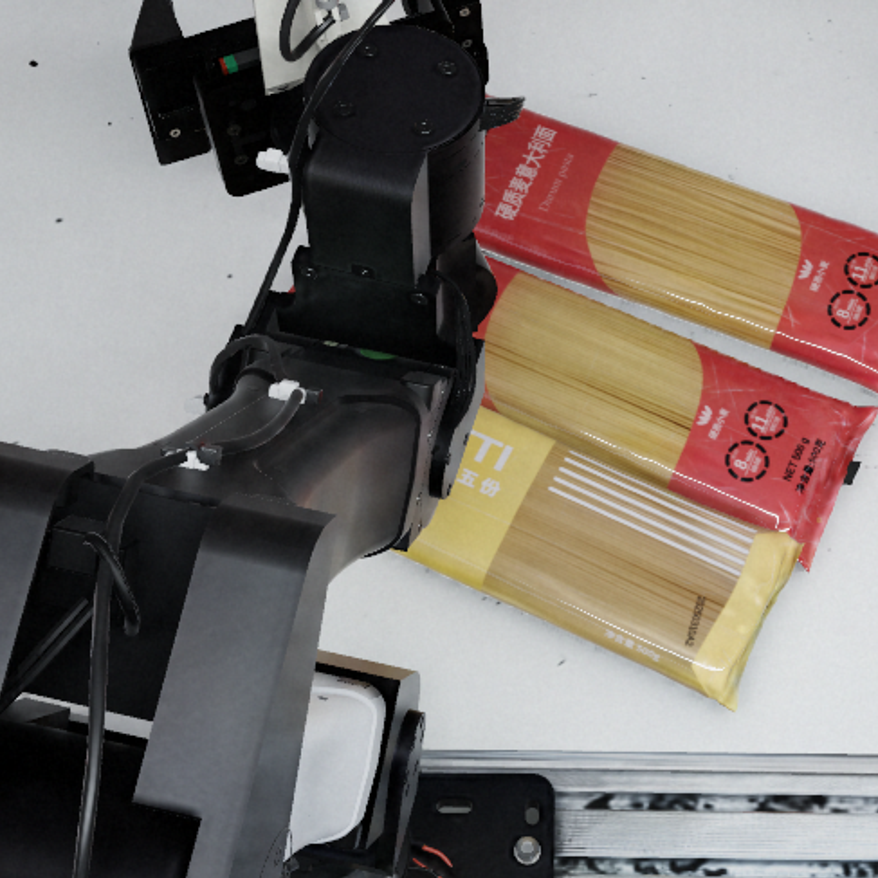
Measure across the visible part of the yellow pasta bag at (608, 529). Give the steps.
True size ≈ 8.3 cm
Edge pixels: (562, 630), (635, 474)
Apparent size = √((635 - 562)² + (630 - 474)²) = 172 px
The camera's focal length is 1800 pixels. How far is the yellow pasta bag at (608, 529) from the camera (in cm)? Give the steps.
Depth = focal length · true size / apparent size = 1800 · 8.3 / 172 = 86.9 cm
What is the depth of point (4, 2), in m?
0.993
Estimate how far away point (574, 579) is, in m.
0.829
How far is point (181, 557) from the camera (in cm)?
43.7
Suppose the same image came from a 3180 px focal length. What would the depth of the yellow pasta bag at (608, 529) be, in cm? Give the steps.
Depth = focal length · true size / apparent size = 3180 · 8.3 / 172 = 153.5 cm
